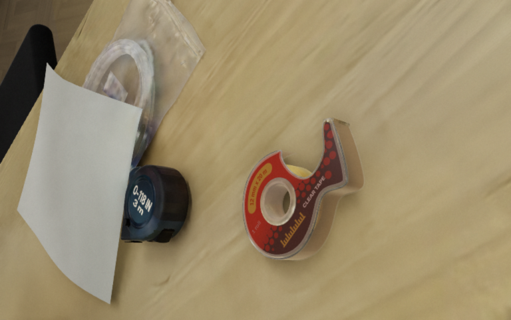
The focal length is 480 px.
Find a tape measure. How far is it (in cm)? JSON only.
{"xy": [167, 207], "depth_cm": 35.8}
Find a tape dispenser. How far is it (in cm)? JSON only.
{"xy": [319, 197], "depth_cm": 26.6}
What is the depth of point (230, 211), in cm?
34.2
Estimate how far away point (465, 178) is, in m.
0.23
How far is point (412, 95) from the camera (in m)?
0.25
